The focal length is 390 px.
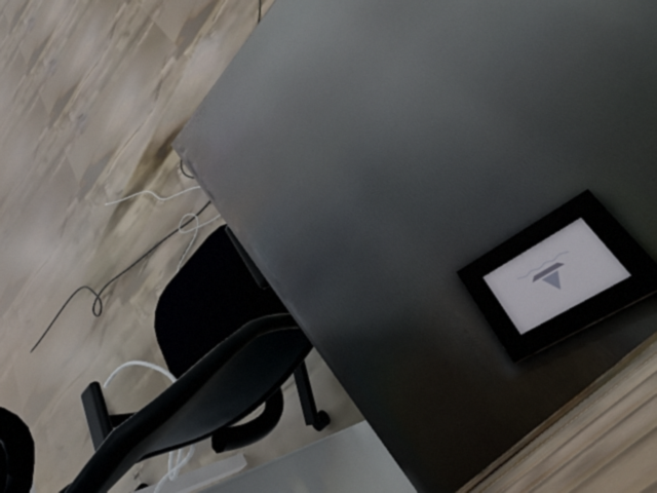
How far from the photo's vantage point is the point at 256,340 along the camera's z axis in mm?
692

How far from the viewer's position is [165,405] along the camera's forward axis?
0.43 meters

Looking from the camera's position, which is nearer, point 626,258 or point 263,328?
point 626,258

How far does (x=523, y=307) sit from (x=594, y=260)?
86 mm

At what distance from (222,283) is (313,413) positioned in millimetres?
544

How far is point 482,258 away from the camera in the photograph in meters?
0.47

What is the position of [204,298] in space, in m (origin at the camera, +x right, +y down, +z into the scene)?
(-0.353, 0.148, 1.118)

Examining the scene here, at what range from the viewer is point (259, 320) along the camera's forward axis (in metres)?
0.67

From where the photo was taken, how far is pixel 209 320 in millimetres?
1091

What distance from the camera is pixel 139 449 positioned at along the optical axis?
0.46m

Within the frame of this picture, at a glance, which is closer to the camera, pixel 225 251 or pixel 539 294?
pixel 539 294

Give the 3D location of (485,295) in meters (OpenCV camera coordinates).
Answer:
(0.183, 0.057, 0.459)

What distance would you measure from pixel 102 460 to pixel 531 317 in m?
0.47

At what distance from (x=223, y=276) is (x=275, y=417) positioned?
397 mm

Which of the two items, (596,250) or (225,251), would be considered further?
(225,251)

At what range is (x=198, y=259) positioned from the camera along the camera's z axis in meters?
1.16

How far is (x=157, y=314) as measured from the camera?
1.21 m

